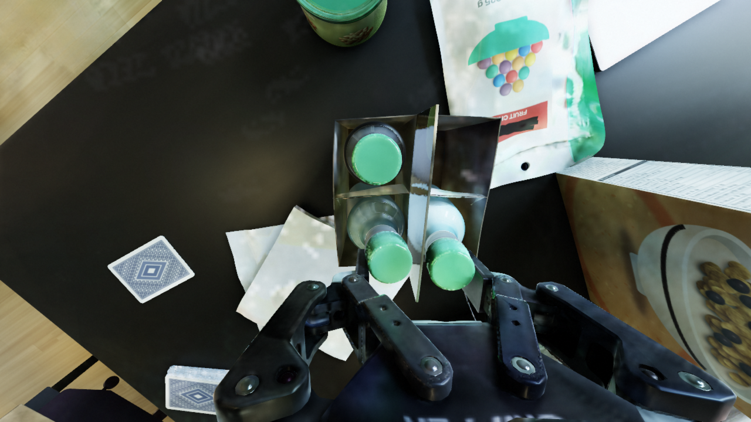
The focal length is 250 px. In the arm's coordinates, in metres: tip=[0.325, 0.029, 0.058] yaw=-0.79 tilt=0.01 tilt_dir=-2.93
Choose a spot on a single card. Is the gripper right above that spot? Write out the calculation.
Single card: at (145, 268)
Going straight down, the gripper lands at: (407, 248)
Error right in the picture ≈ -0.309 m
Error up in the picture ≈ -0.085 m
Picture right, in the arm's axes = (cos(yaw), sin(yaw)) = (cos(-0.79), sin(-0.79)) = (0.704, -0.710)
Picture up, in the arm's axes = (-sin(yaw), cos(yaw)) = (0.710, 0.704)
Move = error right × picture right + error up × picture up = -0.309 × (0.704, -0.710) + (-0.085) × (0.710, 0.704) = (-0.278, 0.160) m
Goal = tip + move = (0.325, 0.029) + (-0.278, 0.160) = (0.047, 0.189) m
Distance to move = √((-0.278)² + 0.160²) = 0.321 m
Lined up (within 0.02 m)? 0.321 ≥ 0.02, so no
